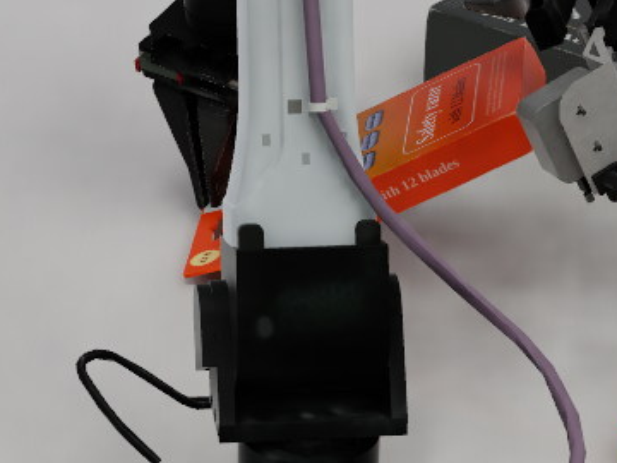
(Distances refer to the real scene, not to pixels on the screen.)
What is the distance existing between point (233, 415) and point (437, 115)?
33.8 centimetres

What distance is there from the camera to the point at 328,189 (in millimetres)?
1396

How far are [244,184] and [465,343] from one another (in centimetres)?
28.9

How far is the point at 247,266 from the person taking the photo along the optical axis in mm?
1391

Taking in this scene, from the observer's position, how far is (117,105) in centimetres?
190.8

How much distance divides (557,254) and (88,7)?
0.429 meters

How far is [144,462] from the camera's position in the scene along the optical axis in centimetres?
153.6

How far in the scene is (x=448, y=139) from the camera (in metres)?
1.657

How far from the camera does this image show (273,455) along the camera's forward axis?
1.409 meters

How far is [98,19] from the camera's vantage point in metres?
2.026

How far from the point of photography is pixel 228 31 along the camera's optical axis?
171.6cm

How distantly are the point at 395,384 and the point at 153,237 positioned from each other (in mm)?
367

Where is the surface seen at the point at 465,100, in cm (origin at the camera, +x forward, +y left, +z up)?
(169.2, -8.1, 6.8)

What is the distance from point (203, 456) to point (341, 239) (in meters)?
0.188

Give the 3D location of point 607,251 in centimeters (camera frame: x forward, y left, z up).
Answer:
(175.3, -16.0, -1.1)

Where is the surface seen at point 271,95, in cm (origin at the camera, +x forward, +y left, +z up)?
(139.0, 1.6, 5.8)

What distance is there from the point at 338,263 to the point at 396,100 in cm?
36.2

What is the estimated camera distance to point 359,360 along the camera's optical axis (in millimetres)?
1406
